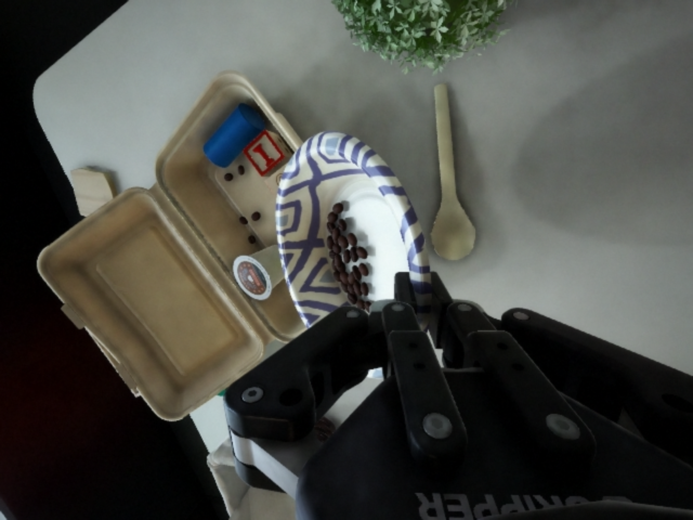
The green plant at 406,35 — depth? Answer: ~18.2 cm
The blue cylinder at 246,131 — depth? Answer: ~29.9 cm
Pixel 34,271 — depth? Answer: ~76.7 cm
